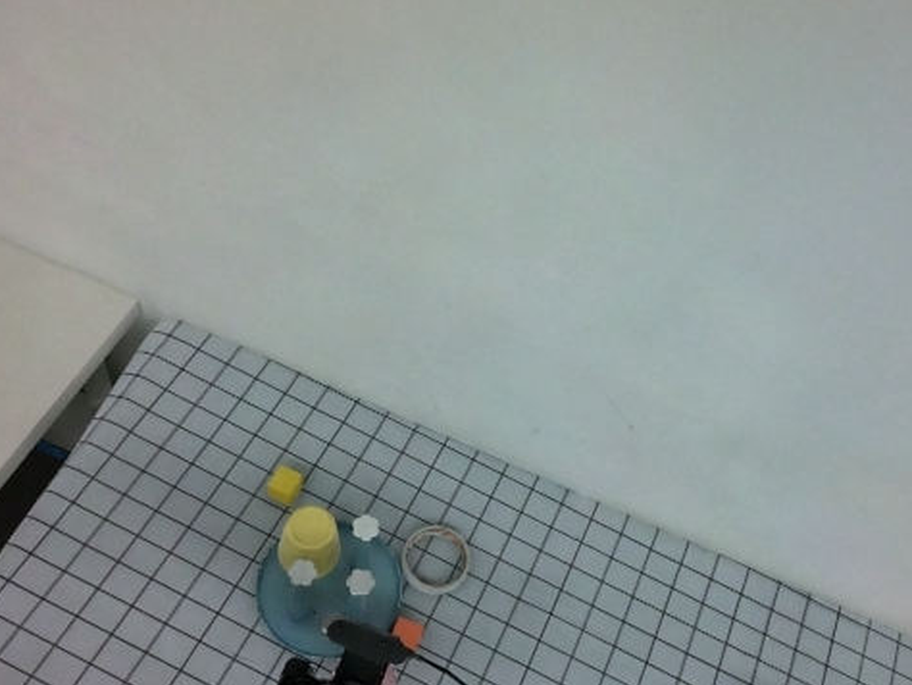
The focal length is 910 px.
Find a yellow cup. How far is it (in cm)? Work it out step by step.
Location: (299, 541)
Opposite edges: (278, 542), (338, 542)
Apparent span = 338 − 278 = 60 px
Physical span ≈ 7.1 cm
Depth = focal length × physical span / apparent span = 910 × 7.1 / 60 = 107.7 cm
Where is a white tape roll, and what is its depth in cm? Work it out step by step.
Location: (439, 528)
Opposite edges: (435, 525), (435, 594)
Apparent span = 594 − 525 = 69 px
Physical span ≈ 9.4 cm
Depth = focal length × physical span / apparent span = 910 × 9.4 / 69 = 124.0 cm
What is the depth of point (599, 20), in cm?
73.2
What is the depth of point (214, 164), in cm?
103.6
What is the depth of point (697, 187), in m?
0.828
